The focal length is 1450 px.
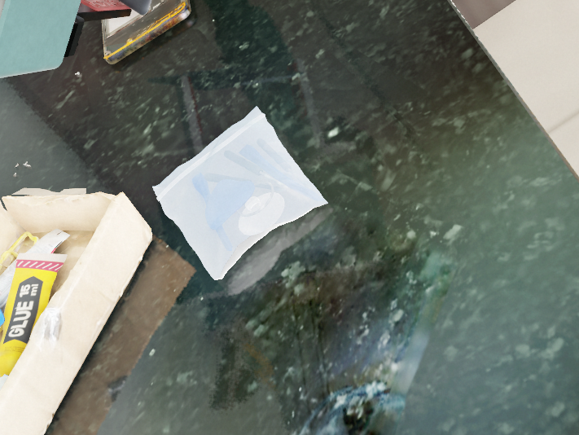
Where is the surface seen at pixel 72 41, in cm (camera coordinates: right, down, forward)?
(-13.7, -11.1, 91.4)

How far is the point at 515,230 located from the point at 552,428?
0.119 metres

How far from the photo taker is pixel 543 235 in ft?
2.204

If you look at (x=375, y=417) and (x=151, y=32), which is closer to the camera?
(x=375, y=417)

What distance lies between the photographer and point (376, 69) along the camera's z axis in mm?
833

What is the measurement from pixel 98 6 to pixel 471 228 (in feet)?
1.155

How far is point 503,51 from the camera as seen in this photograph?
7.127 ft

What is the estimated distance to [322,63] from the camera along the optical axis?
868 mm

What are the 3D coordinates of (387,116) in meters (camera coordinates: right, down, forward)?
(0.054, -0.056, 0.798)

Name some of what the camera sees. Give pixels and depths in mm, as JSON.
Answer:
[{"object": "open phone", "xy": [162, 19], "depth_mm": 1001}, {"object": "zip bag", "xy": [243, 209], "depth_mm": 787}]

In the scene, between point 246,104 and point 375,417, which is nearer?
point 375,417

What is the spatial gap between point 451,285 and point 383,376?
5.5cm

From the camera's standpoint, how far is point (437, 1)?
2.769 feet

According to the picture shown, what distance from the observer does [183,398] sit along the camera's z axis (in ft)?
2.420

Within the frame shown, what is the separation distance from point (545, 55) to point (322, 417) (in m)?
1.518

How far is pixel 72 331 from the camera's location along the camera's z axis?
0.797 meters

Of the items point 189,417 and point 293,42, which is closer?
point 189,417

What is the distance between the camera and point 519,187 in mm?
702
